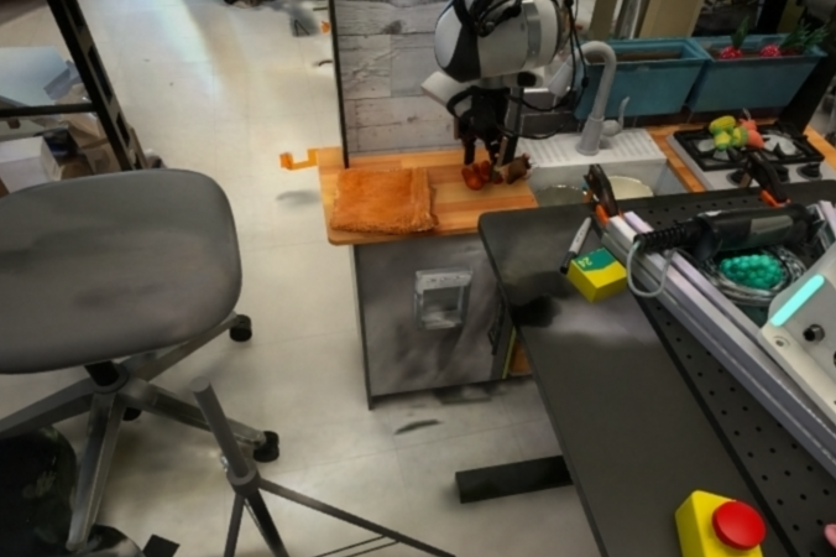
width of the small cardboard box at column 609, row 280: 62mm.
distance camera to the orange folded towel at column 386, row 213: 1012mm.
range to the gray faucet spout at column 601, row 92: 1100mm.
